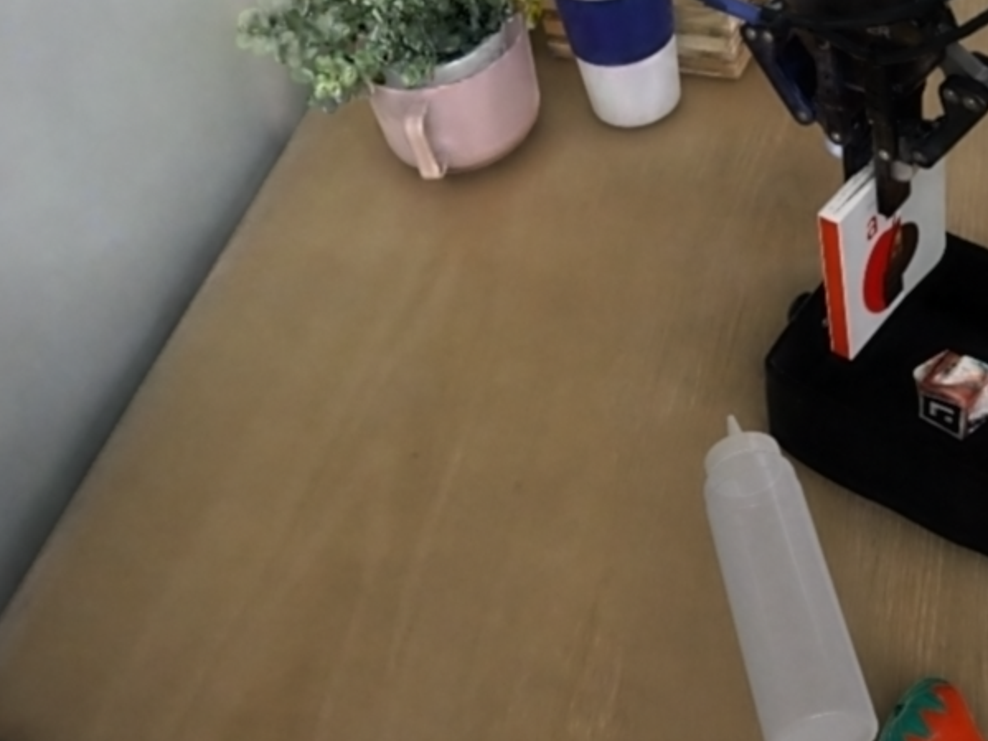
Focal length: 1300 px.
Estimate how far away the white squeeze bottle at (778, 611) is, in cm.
61.3
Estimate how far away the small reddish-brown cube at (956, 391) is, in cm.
68.7
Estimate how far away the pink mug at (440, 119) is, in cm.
94.5
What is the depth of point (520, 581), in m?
0.691
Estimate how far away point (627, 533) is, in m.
0.703
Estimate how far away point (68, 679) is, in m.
0.691
